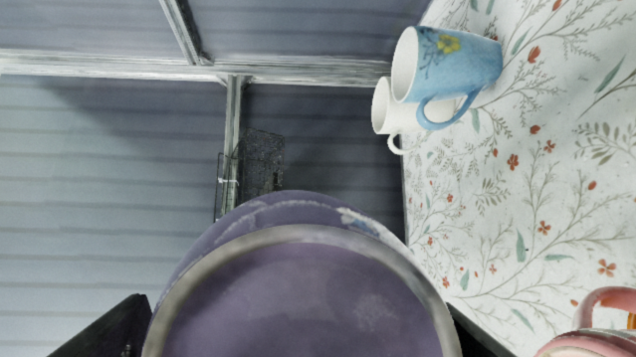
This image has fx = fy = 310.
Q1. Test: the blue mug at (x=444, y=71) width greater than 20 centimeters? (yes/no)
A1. No.

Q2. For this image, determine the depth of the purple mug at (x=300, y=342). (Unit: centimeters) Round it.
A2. 7 centimeters.

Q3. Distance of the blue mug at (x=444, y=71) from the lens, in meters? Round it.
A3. 0.34 meters.

